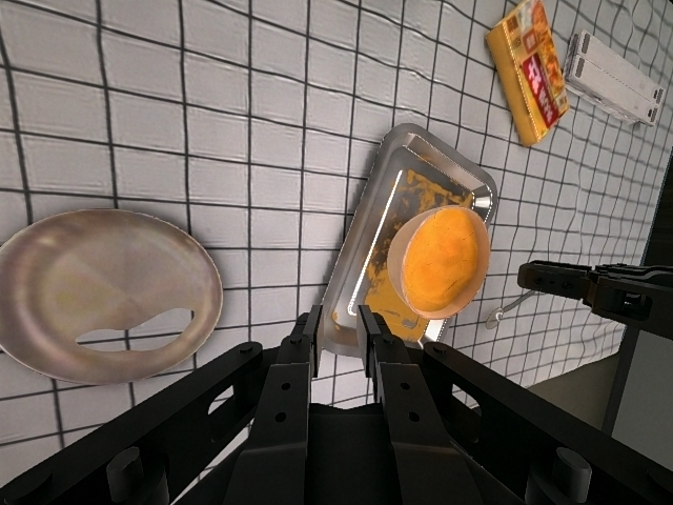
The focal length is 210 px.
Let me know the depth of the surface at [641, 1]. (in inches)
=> 13.1 inches
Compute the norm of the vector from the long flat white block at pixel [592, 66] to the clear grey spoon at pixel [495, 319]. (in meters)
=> 0.395 meters
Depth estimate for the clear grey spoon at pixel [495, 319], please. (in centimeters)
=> 33.3 centimeters
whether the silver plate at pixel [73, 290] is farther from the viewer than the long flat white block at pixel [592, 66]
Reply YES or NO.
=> NO
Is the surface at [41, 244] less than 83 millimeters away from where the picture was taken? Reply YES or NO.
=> NO
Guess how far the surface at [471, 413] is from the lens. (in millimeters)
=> 75 millimeters
